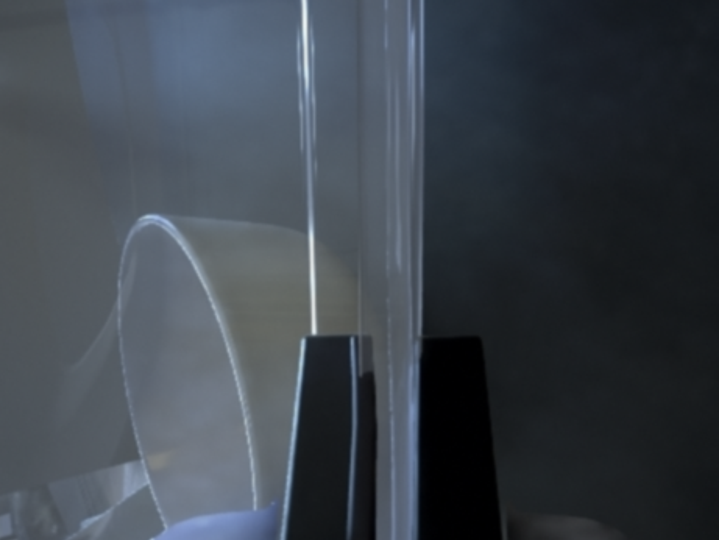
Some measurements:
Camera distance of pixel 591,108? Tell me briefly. Roughly 0.317 m from the viewpoint.
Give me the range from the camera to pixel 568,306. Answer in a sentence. That's 0.342 m.
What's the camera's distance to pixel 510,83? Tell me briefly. 0.349 m or so.
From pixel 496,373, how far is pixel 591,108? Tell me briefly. Close to 0.109 m.
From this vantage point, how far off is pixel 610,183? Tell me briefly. Estimated at 0.315 m.
